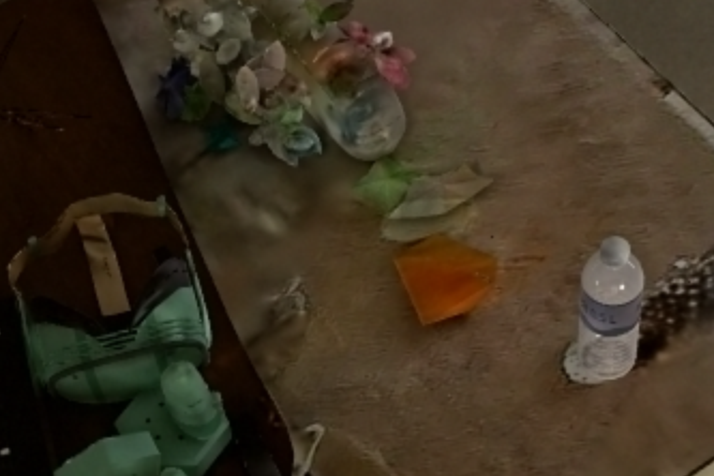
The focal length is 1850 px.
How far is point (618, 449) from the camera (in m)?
1.890
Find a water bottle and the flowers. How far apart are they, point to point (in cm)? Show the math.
Water bottle: at (607, 311), depth ≈ 182.4 cm
Flowers: at (245, 65), depth ≈ 202.0 cm
Offset across the image ≈ 47.4 cm
Depth offset = 202.0 − 182.4 = 19.6 cm
Total distance = √(offset across the image² + depth offset²) = √(47.4² + 19.6²) = 51.3 cm
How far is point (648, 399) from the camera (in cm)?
191.9
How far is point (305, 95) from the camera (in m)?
2.038
